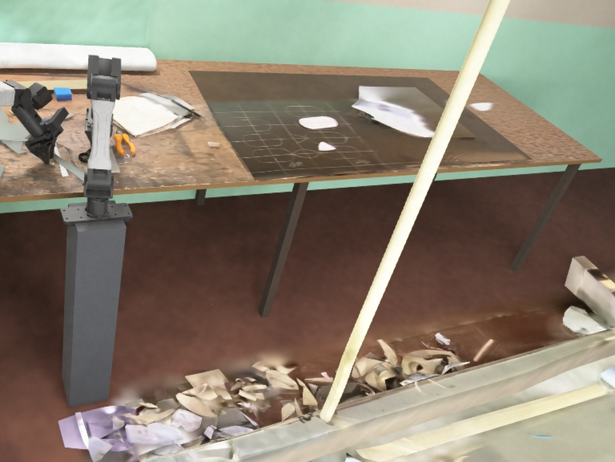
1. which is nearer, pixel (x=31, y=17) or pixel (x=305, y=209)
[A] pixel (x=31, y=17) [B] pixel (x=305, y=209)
A
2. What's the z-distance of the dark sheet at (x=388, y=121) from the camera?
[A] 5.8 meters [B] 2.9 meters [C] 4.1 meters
B
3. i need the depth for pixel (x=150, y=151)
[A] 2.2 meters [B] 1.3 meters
A
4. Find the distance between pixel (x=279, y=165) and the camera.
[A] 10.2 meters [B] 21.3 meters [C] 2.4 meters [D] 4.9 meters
C
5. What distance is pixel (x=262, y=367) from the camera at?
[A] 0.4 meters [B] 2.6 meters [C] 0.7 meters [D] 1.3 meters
B
